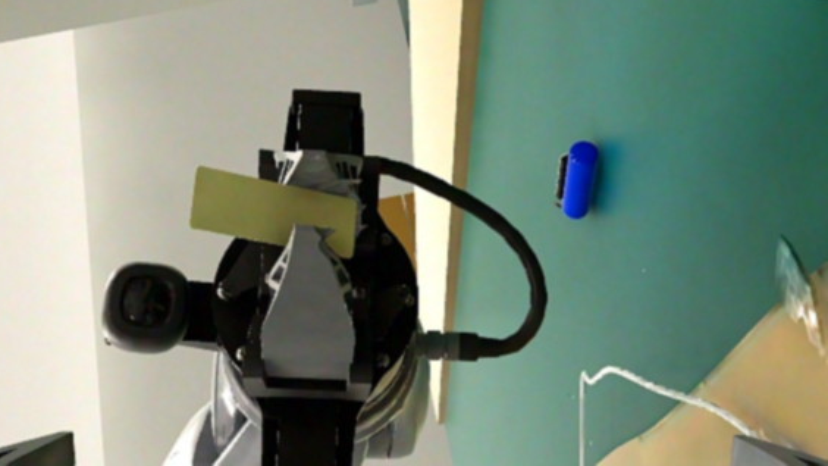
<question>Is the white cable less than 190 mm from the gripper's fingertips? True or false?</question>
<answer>false</answer>
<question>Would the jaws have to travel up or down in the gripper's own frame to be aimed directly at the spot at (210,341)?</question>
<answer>down</answer>
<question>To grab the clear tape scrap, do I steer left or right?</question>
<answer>right</answer>
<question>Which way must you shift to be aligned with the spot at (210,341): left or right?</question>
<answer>left</answer>
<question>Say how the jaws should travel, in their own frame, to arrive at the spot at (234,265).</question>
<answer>left 54 mm, down 35 mm, forward 188 mm</answer>
